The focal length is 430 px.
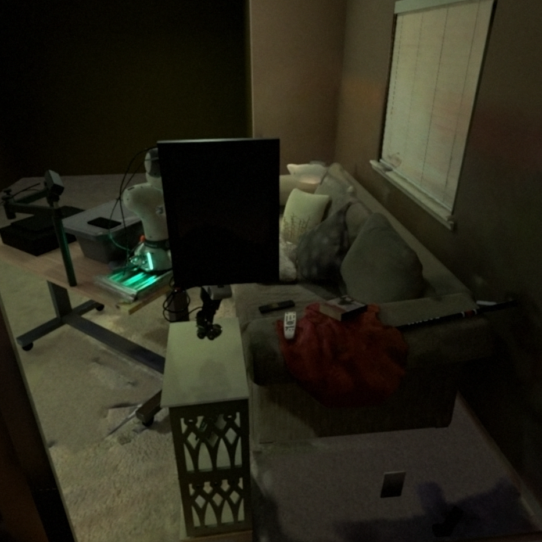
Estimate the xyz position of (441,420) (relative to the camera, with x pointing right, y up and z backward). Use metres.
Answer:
(0.808, -0.706, -2.055)

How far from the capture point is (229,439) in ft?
5.175

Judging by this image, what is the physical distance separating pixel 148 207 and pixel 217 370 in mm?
784

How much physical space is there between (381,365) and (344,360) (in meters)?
0.165

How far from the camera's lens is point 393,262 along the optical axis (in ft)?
6.344

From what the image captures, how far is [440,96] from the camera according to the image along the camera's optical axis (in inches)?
91.47

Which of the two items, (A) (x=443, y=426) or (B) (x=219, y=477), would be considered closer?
(B) (x=219, y=477)

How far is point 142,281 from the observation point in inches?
75.51

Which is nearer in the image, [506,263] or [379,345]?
[379,345]

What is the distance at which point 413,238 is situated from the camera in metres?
2.425

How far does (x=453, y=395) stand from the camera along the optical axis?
2001mm

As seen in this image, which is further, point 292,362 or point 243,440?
point 292,362

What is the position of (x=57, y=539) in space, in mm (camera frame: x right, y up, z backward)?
(-669, -839, -1349)

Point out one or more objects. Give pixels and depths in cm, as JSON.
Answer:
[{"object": "book", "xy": [334, 311], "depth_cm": 162.5}, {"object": "red cloth", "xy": [356, 365], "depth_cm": 157.3}, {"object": "side table", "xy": [208, 372], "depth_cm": 137.5}, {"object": "dark patterned pillow", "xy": [331, 252], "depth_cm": 244.5}]

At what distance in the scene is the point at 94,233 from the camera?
1930 mm

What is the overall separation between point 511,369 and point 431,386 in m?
0.334

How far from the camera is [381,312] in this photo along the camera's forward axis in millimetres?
1766

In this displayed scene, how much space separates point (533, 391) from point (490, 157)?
993 millimetres
